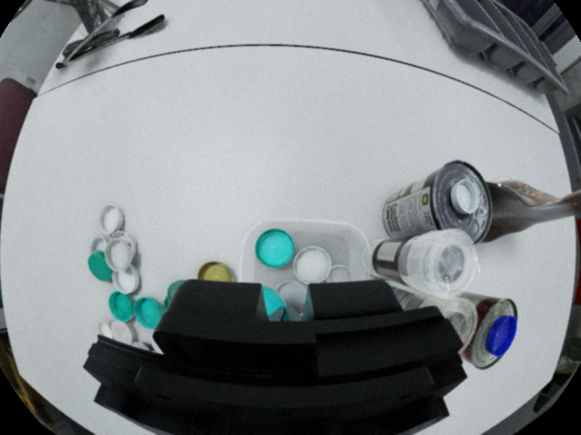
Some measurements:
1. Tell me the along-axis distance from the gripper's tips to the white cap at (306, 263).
About 8.9 cm
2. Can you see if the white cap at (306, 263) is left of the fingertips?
No
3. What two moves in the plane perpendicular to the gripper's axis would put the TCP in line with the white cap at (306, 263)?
2.3 cm right / 2.8 cm down
